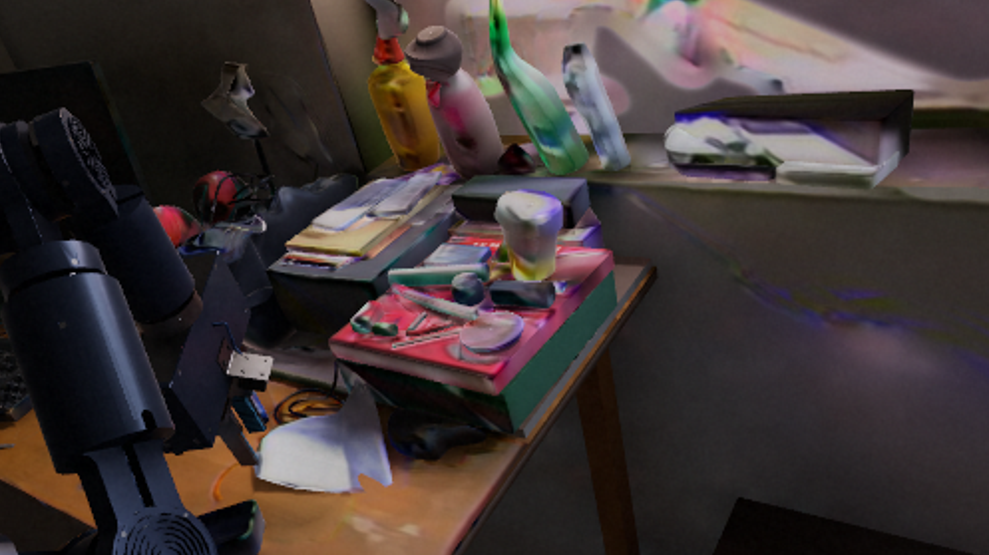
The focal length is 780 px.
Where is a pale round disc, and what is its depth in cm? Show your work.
Pixel: (502, 327)
Edges: (465, 347), (523, 318)
Apparent size = √((523 − 465)² + (347 − 318)²) = 65 px
True size ≈ 6.4 cm
Depth = focal length × true size ÷ apparent size = 780 × 6.4 ÷ 65 = 76.8 cm
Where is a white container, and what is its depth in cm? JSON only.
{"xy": [534, 253], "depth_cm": 80.6}
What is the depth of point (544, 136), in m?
0.94
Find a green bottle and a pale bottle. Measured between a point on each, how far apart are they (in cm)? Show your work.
Green bottle: at (536, 120), depth ≈ 93.5 cm
Pale bottle: at (580, 84), depth ≈ 88.4 cm
Gap in the image plane ≈ 5.0 cm
Depth gap = 93.5 − 88.4 = 5.1 cm
Total distance = √(gap in the image plane² + depth gap²) = √(5.0² + 5.1²) = 7.1 cm
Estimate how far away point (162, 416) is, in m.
0.48
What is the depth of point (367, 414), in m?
0.82
